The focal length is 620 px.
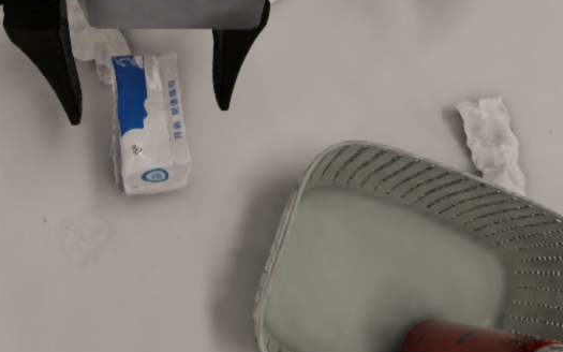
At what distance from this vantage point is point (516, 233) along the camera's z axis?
1.454 feet

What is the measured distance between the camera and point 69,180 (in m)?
0.42

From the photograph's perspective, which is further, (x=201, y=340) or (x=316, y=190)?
(x=316, y=190)

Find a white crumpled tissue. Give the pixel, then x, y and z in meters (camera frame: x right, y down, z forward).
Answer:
[495, 138], at (0.167, -0.029, 0.483)

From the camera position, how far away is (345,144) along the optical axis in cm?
36.4

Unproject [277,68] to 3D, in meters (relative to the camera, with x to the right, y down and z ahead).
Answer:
(-0.003, -0.080, 0.461)

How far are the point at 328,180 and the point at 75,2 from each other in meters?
0.21

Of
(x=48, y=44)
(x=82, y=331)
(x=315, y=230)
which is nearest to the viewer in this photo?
(x=48, y=44)

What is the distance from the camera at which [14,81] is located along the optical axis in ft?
1.38

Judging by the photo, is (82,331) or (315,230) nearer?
(82,331)

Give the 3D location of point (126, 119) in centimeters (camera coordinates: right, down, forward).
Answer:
(-8.1, -3.0, 32.6)

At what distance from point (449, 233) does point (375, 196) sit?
2.57 inches

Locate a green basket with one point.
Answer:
(354,284)

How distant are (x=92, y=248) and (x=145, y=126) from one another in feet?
0.42

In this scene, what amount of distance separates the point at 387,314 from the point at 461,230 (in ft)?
0.28

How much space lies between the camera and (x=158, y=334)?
16.50 inches

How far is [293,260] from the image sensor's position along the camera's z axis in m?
0.44

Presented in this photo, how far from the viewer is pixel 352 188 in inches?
17.85

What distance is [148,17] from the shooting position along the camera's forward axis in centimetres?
22.6
